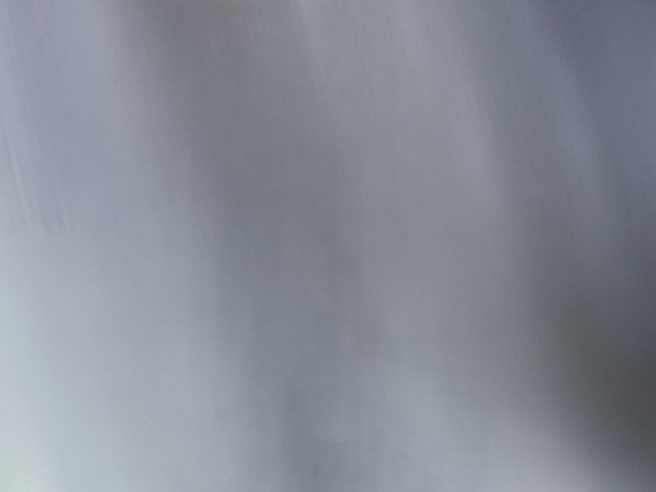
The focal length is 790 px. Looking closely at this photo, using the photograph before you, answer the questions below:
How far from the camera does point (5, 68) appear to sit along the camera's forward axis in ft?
0.72

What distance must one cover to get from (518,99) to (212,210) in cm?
8.9

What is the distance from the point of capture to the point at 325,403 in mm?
210

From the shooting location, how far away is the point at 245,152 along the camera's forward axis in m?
0.22

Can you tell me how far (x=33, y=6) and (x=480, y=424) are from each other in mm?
167

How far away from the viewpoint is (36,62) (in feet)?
0.72

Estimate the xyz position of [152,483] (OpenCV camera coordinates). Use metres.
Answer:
(-0.046, 0.062, 0.210)

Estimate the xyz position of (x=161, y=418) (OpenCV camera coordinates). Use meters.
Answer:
(-0.044, 0.046, 0.211)

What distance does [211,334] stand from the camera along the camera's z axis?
21.3 cm

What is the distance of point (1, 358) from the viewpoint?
214 millimetres

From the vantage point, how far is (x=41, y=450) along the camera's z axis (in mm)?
212

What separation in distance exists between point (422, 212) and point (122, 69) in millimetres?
91

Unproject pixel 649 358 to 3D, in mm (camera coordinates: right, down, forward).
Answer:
(86, 30, 208)

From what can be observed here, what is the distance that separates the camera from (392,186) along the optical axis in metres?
0.21

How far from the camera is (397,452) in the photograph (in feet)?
0.69

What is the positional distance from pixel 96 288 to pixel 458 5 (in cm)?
12.6

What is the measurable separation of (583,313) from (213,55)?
0.404 ft

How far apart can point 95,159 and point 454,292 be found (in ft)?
0.34
